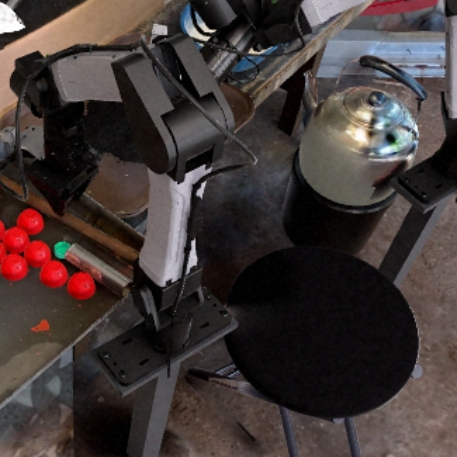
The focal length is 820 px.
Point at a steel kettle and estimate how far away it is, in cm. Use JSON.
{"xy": [362, 134], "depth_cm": 154.3}
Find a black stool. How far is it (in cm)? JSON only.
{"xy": [303, 331], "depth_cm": 124.3}
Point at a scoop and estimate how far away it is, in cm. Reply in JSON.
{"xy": [9, 23], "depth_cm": 137.5}
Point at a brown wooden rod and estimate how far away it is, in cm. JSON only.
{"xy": [101, 242], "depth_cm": 125.7}
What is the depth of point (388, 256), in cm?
161.6
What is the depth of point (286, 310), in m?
1.26
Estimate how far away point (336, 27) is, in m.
1.66
